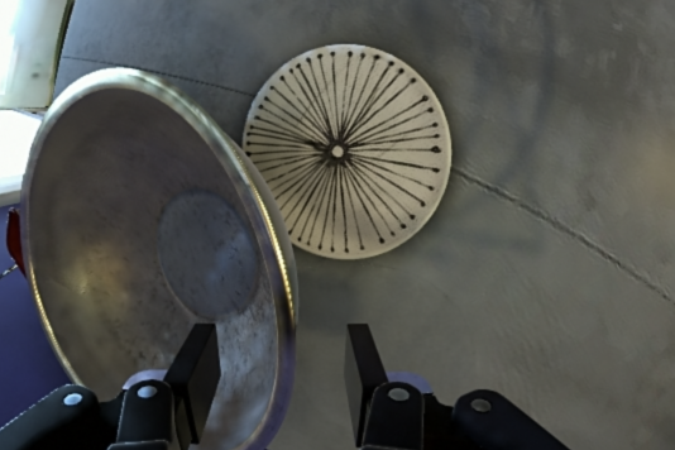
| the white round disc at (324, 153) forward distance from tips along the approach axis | 0.064 metres. |
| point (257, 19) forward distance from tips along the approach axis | 0.088 metres. |
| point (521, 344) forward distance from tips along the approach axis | 0.030 metres. |
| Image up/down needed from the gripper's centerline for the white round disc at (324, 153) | Up. |
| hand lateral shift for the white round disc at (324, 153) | 0.017 metres right. |
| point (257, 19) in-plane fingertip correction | 0.017 metres left, 0.140 metres up. |
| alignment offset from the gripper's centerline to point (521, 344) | 0.116 metres right, 0.020 metres down. |
